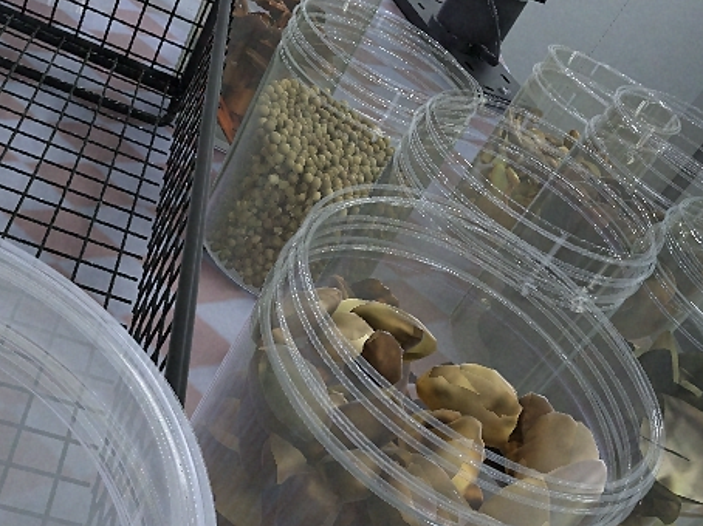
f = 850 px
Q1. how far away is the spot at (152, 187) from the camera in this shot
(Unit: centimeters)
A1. 38.9 cm

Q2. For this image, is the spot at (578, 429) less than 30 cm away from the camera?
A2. yes

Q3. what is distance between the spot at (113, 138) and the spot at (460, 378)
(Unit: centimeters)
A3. 27.1 cm

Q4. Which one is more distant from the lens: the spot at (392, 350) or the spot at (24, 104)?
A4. the spot at (24, 104)

